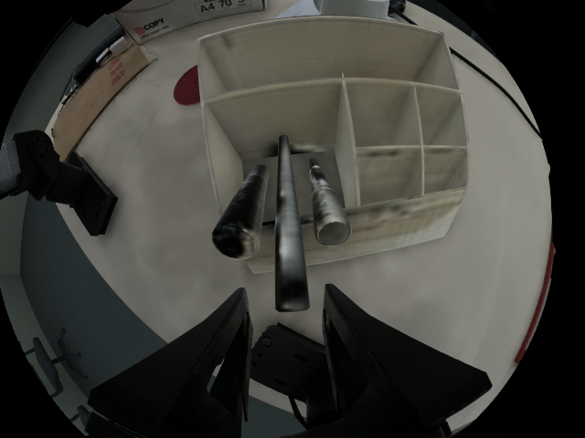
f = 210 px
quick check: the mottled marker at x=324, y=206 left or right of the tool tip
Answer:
right
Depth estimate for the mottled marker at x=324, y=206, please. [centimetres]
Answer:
12.0
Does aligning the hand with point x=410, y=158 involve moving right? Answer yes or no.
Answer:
Yes
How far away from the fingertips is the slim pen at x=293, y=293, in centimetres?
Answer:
1.2
